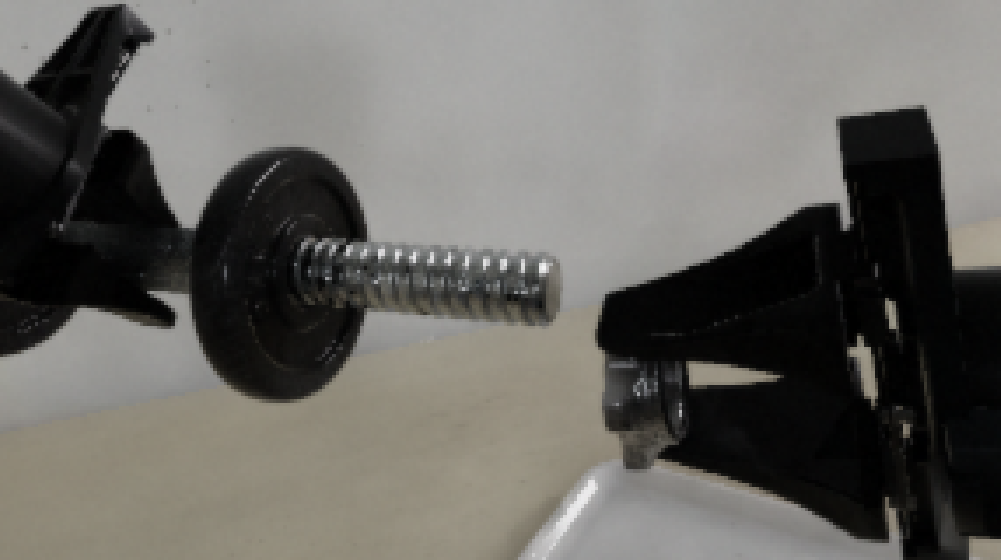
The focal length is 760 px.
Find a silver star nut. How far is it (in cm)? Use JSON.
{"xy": [659, 421], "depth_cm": 22.9}
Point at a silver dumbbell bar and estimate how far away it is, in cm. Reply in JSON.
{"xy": [512, 295], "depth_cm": 23.7}
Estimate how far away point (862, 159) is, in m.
0.172
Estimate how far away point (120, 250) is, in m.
0.298
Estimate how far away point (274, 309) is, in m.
0.263
